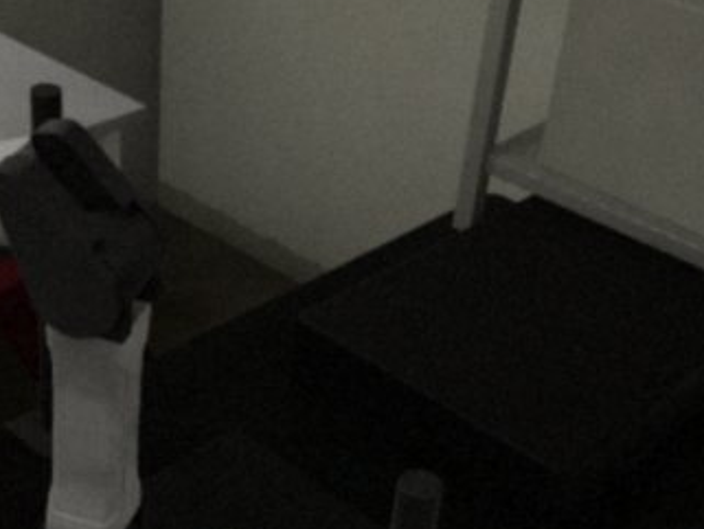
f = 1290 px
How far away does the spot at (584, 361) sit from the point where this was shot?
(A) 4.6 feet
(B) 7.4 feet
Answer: (A)
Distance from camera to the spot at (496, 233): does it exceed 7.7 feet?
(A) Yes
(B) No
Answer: (B)
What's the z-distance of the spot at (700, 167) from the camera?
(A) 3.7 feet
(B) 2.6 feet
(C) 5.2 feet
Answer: (C)
